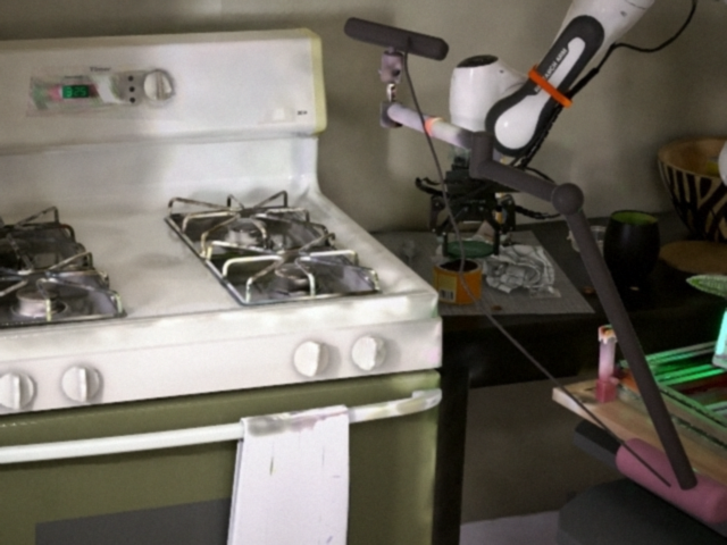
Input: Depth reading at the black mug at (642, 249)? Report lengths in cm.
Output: 348
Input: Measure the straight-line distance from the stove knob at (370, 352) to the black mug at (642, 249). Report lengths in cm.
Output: 82
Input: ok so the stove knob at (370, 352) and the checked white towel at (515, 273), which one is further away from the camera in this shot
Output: checked white towel
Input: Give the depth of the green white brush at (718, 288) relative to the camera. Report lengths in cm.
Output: 344
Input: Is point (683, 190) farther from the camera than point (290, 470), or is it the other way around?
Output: point (683, 190)
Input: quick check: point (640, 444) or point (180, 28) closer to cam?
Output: point (640, 444)
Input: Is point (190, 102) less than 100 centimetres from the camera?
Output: no
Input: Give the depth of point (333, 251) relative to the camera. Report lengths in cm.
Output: 298
